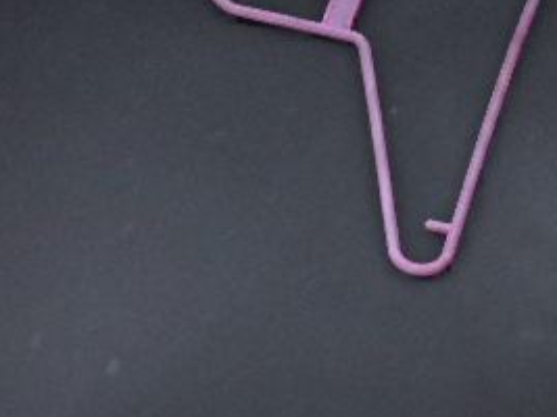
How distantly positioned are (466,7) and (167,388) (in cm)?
34.5

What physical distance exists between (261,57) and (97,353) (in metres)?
0.246

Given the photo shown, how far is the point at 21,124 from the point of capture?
86.36 inches

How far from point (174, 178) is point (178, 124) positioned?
0.043 m

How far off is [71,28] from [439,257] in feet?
0.934

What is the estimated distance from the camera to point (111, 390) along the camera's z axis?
2.064 m

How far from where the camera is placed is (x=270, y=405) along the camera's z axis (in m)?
2.057

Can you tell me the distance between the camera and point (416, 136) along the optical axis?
7.178 ft

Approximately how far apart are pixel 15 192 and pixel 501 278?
291mm

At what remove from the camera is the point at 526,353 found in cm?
208.2

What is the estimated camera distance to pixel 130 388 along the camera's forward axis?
2065 millimetres

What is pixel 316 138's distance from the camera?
2.187 metres

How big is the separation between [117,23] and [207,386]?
0.937 feet

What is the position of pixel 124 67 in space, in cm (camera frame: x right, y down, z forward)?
(-9.3, -8.5, 222.3)

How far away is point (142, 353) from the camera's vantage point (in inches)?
81.94

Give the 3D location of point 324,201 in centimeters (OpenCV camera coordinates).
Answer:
(2.7, -0.4, 215.5)

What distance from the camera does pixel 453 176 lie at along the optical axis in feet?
7.112

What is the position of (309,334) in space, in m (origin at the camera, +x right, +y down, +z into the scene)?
(0.018, 0.072, 2.090)
